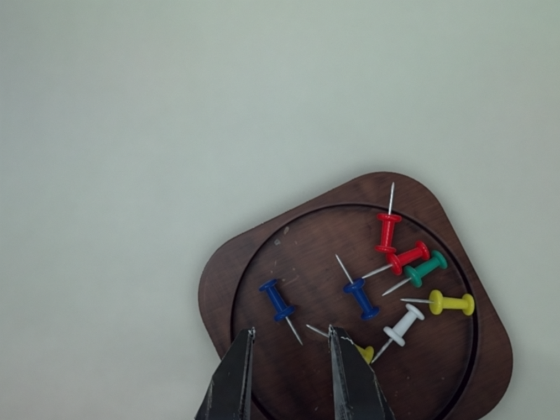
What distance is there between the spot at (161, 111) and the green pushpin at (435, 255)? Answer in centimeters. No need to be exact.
11 cm
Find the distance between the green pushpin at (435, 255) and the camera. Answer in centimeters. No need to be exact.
13 cm
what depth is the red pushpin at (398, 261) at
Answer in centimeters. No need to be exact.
13 cm
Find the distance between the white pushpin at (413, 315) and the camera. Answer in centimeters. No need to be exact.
13 cm
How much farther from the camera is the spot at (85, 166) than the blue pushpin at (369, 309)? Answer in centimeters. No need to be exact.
2 cm
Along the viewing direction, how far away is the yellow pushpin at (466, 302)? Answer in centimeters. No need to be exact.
13 cm
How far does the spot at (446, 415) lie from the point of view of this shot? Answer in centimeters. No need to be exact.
13 cm
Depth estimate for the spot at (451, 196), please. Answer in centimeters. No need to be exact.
15 cm
